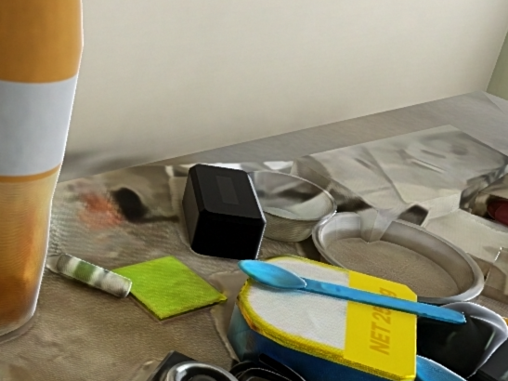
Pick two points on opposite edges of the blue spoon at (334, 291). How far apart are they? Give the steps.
Physical span ≈ 18.8 cm
Edge pixels: (238, 267), (466, 324)
Span in the image = √((466 - 238)² + (324 - 267)²) = 235 px
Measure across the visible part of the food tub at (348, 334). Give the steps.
Physical span ≈ 13.5 cm
Edge pixels: (240, 310), (415, 350)
Span in the image = √((415 - 240)² + (350 - 310)²) = 180 px
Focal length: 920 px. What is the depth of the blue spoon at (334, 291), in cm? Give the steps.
Distance from the camera = focal length × physical span / span in the image = 920 × 18.8 / 235 = 73.6 cm
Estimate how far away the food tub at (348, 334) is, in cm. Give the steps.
Distance from the camera = focal length × physical span / span in the image = 920 × 13.5 / 180 = 69.0 cm
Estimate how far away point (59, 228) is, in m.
0.85
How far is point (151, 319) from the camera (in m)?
0.74
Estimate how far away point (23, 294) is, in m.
0.67
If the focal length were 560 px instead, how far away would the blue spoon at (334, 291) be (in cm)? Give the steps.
Distance from the camera = focal length × physical span / span in the image = 560 × 18.8 / 235 = 44.8 cm
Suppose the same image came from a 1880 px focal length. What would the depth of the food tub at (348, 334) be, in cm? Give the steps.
Distance from the camera = focal length × physical span / span in the image = 1880 × 13.5 / 180 = 141.0 cm
